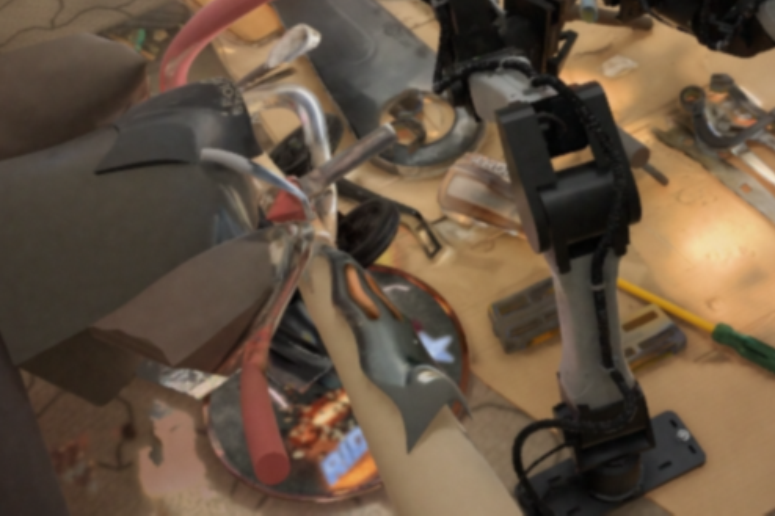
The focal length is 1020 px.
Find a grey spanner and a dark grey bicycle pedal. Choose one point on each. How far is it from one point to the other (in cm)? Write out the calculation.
Grey spanner: at (755, 198), depth: about 130.6 cm
Dark grey bicycle pedal: at (512, 322), depth: about 120.7 cm
Difference across the image: about 35.6 cm
Depth difference = 130.6 - 120.7 = 9.9 cm
Total distance = sqrt(difference across the image^2 + depth difference^2) = sqrt(35.6^2 + 9.9^2) = 37.0 cm
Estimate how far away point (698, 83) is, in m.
1.466
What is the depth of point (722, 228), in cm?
128.6
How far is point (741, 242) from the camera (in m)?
1.268
